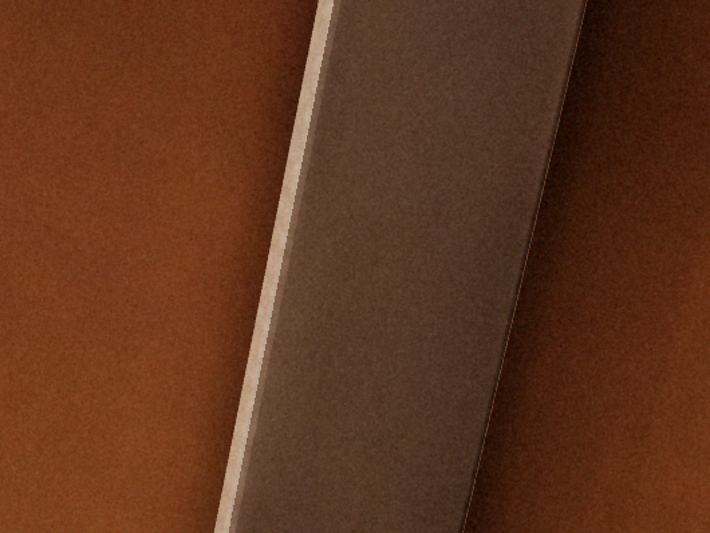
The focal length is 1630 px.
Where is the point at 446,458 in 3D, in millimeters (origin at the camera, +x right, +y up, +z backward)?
(10, -20, -174)

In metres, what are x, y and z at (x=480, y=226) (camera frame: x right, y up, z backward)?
(0.013, 0.004, -0.168)

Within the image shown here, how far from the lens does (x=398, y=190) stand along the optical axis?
167 millimetres

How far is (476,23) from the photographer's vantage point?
0.164 meters

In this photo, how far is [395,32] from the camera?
16.3 cm

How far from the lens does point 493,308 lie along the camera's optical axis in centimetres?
17.0

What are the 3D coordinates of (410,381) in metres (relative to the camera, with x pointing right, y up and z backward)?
(0.006, -0.012, -0.171)

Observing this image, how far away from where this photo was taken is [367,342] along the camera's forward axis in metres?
0.170

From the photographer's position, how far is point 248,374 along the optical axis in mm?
179

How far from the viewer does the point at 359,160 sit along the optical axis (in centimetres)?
16.5

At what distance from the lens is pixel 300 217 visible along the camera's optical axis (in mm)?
166

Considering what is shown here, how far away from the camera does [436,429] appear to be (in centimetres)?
17.3
